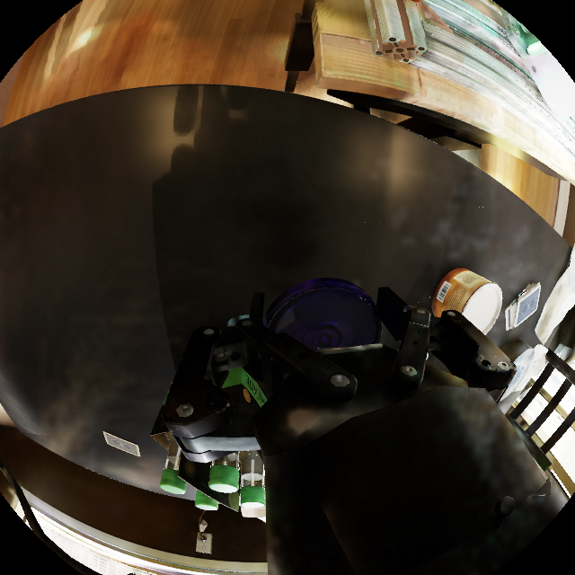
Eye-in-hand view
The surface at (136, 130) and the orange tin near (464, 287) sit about 41.2 centimetres from each other.
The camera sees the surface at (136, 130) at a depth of 18.3 centimetres.
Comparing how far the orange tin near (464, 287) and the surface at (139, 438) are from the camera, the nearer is the orange tin near (464, 287).
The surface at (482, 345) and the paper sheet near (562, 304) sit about 72.4 centimetres from each other.
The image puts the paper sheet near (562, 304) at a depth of 35.6 centimetres.
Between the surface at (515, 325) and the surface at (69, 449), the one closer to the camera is the surface at (515, 325).
